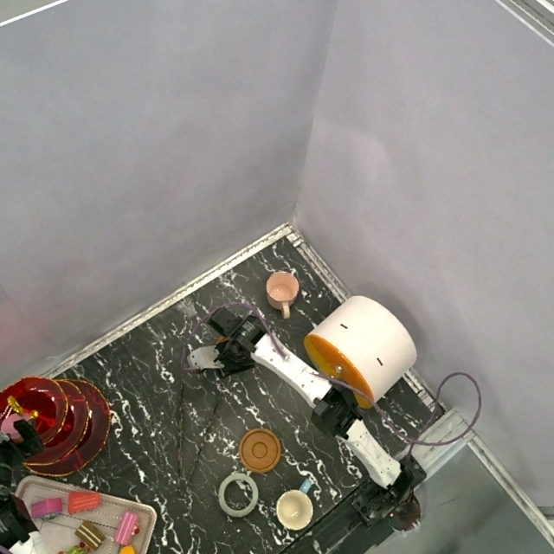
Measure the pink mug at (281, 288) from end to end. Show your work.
Real size ≈ 10.8 cm
Edges: (275, 308), (287, 272)
Apparent size = √((287 - 275)² + (308 - 272)²) = 38 px
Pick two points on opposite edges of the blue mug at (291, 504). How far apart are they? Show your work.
Real size ≈ 8.6 cm
Edges: (276, 504), (311, 504)
Apparent size = 311 - 276 = 35 px
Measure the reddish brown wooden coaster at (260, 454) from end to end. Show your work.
Real size ≈ 11.0 cm
Edges: (238, 450), (281, 450)
Apparent size = 281 - 238 = 43 px
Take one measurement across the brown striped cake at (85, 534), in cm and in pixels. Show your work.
Real size ≈ 6.8 cm
Edges: (78, 528), (99, 547)
Apparent size = √((99 - 78)² + (547 - 528)²) = 28 px
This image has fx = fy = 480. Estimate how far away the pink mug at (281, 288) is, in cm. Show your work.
Distance from the camera = focal length · real size / apparent size = 480 · 10.8 / 38 = 136.4 cm
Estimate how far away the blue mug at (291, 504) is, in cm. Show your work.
Distance from the camera = focal length · real size / apparent size = 480 · 8.6 / 35 = 117.9 cm
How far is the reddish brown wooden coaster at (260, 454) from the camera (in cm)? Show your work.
Distance from the camera = focal length · real size / apparent size = 480 · 11.0 / 43 = 122.8 cm
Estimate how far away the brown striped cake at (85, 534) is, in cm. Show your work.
Distance from the camera = focal length · real size / apparent size = 480 · 6.8 / 28 = 116.6 cm
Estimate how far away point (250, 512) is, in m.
1.199
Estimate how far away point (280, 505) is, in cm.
119.8
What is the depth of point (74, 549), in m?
1.117
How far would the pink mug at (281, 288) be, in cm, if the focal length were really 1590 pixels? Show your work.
Distance from the camera = focal length · real size / apparent size = 1590 · 10.8 / 38 = 451.9 cm
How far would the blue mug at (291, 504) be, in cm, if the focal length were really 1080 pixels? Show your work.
Distance from the camera = focal length · real size / apparent size = 1080 · 8.6 / 35 = 265.4 cm
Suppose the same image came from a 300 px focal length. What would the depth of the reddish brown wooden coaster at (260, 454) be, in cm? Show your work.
Distance from the camera = focal length · real size / apparent size = 300 · 11.0 / 43 = 76.7 cm
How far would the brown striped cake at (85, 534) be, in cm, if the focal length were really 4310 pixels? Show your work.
Distance from the camera = focal length · real size / apparent size = 4310 · 6.8 / 28 = 1046.7 cm
